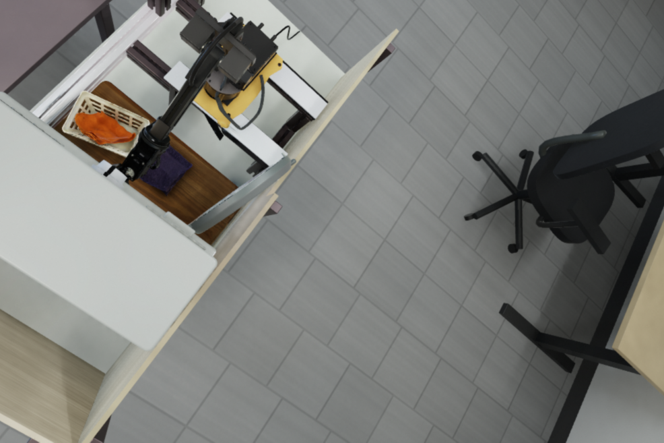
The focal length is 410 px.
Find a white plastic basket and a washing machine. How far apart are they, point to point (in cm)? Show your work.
White plastic basket: at (128, 145), depth: about 97.8 cm
Washing machine: at (25, 220), depth: about 49.0 cm
Offset in the image plane: about 18.5 cm
Depth offset = 97.8 - 49.0 = 48.8 cm
Total distance = sqrt(offset in the image plane^2 + depth offset^2) = sqrt(18.5^2 + 48.8^2) = 52.2 cm
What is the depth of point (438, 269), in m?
2.294
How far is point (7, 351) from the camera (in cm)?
80.9
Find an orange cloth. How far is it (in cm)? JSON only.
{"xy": [93, 127], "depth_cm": 92.9}
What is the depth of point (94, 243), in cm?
51.4
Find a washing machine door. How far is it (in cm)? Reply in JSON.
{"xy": [256, 184], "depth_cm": 73.7}
